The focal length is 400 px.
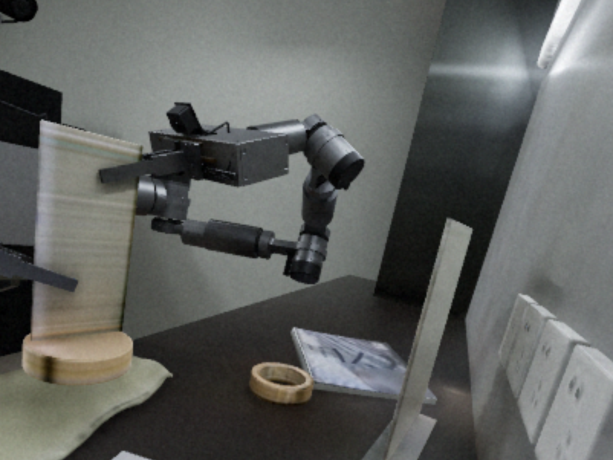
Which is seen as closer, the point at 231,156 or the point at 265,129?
the point at 231,156

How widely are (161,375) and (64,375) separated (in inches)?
8.41

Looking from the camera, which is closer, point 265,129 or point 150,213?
point 265,129

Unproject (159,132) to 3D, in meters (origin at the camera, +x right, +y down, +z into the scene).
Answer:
(-0.177, -0.113, 0.501)

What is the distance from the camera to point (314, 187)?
66.9cm

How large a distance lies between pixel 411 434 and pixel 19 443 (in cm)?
49.4

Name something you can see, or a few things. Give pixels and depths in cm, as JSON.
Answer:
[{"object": "grey magazine", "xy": [330, 358], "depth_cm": 79.1}]

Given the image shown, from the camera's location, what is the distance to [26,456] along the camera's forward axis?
13.30 inches

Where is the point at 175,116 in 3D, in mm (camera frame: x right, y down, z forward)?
(-139, -114, 443)

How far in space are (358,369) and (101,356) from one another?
0.530m

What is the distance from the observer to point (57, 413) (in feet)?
1.374

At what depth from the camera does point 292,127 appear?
1.868 feet

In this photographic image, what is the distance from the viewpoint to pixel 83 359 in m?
0.345

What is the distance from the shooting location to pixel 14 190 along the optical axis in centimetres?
57.2

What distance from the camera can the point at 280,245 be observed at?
828 mm

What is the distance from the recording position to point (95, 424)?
1.337ft

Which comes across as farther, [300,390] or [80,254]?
[300,390]

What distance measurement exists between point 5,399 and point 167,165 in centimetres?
33.9
